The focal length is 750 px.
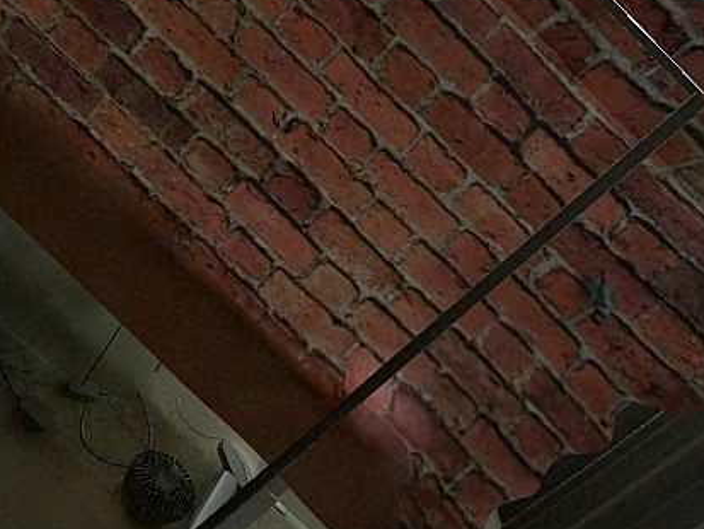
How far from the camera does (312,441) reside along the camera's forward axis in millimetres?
1282

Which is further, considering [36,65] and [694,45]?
[36,65]

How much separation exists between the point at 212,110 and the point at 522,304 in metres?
0.62

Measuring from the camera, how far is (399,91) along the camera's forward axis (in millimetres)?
1166

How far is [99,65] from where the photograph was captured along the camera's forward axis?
1233 millimetres

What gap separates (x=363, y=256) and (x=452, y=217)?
167mm

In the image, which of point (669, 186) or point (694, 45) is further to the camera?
point (669, 186)

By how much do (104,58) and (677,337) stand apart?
3.436ft

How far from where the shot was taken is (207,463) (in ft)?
7.66

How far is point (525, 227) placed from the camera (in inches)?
48.41

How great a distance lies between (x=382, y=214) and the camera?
1259 mm

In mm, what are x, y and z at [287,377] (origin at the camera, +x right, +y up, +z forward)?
(-115, -200, 1376)

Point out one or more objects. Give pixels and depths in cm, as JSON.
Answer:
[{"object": "black ribbed cylinder", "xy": [147, 482], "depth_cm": 199.8}]

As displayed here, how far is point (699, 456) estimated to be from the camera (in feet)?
8.57

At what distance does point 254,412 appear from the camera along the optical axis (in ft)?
4.62

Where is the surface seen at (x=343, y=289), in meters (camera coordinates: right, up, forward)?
(-0.014, -0.041, 1.315)

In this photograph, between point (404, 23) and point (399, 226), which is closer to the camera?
point (404, 23)

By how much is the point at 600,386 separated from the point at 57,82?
1.06 metres
